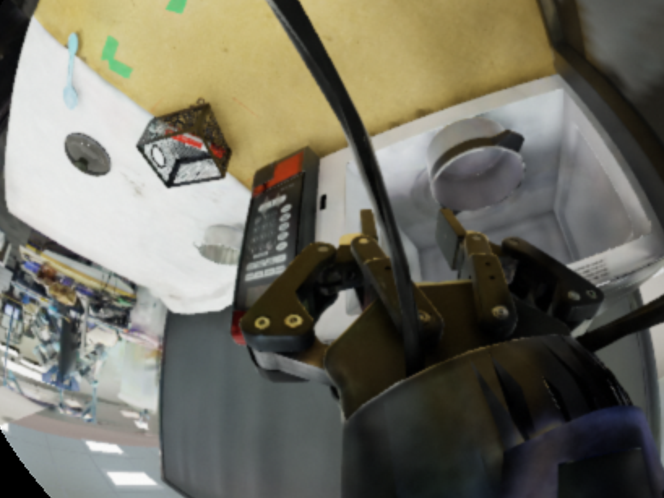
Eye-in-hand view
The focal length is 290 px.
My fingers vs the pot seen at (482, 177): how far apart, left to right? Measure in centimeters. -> Right 16.1 cm
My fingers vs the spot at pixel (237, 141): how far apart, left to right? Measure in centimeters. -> Left 21.1 cm
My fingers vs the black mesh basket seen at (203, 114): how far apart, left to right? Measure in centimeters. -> Left 22.8 cm
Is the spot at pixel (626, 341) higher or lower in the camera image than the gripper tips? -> Lower
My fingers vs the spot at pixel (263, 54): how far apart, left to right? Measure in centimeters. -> Left 13.7 cm
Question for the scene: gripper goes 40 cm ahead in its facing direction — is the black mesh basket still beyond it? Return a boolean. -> False
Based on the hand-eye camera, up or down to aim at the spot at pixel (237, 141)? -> Up
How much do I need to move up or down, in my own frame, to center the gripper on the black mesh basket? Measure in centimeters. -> Up 6.6 cm
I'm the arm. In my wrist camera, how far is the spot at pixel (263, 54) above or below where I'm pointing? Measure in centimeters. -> Up 13.3 cm
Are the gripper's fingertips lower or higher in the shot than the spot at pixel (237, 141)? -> Lower
